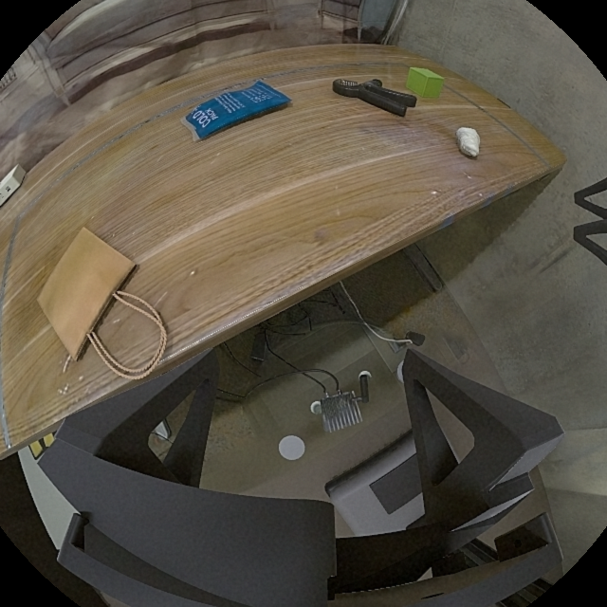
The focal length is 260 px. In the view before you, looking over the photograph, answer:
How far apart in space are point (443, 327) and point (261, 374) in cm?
84.7

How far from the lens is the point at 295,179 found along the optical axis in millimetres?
262

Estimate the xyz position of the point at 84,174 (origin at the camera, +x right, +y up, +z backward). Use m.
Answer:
(-0.390, 0.231, -0.305)

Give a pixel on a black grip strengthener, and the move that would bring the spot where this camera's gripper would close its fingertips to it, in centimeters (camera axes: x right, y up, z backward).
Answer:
(399, 108), offset (14.8, 33.3, -19.1)

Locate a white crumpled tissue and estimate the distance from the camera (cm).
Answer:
(467, 135), 27.3 cm

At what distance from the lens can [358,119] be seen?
1.041 feet

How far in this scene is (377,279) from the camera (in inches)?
46.54

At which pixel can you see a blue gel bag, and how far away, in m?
(207, 119), 0.308 m

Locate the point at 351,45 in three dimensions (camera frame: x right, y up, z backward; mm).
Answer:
(156, 841, -539)

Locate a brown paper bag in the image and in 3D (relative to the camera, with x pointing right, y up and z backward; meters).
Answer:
[84, 283], at (-0.242, 0.023, -0.215)

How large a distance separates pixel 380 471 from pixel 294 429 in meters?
0.379

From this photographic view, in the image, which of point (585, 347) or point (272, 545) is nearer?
point (272, 545)

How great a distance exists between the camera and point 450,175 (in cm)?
27.1

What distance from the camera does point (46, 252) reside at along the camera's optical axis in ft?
0.798

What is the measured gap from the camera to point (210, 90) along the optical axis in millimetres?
385

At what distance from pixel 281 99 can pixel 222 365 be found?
979mm

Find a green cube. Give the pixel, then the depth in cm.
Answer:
(423,83), 34.4 cm

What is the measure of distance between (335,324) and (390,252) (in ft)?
2.854

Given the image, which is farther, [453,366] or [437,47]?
[453,366]

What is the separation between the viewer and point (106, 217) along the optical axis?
0.840 feet

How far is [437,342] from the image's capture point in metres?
1.063

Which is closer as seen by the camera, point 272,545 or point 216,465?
point 272,545
